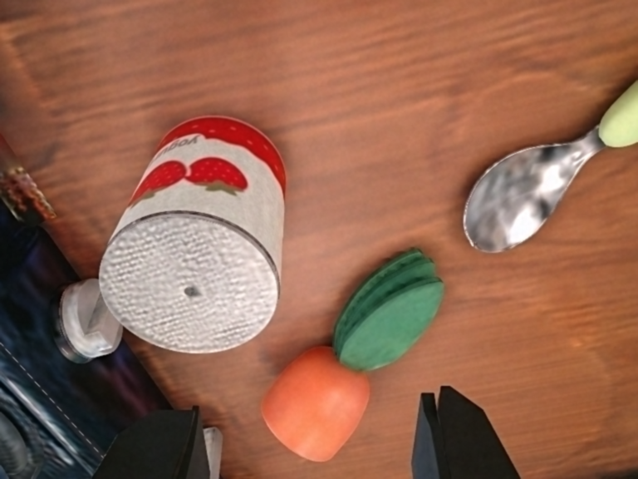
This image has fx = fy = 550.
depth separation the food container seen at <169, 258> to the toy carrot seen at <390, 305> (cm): 7
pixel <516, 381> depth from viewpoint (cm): 25
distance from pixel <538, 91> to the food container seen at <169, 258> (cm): 12
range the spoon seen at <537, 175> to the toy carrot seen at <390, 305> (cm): 7
